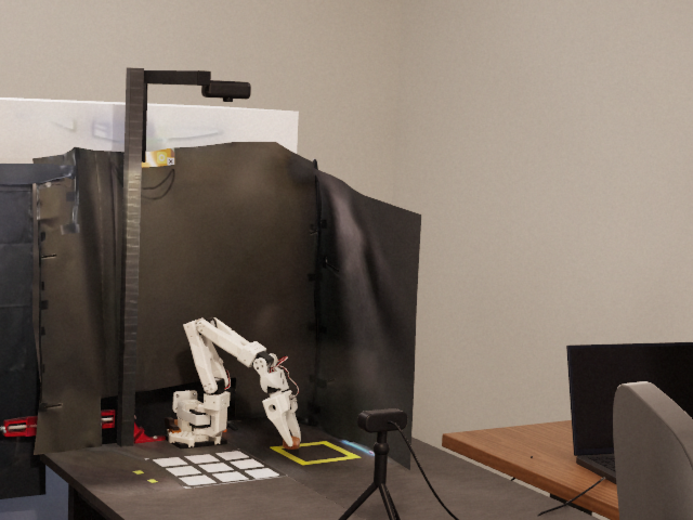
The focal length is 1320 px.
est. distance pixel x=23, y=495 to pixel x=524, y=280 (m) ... 2.02
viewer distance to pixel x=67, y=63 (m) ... 4.10
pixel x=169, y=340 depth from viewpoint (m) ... 2.67
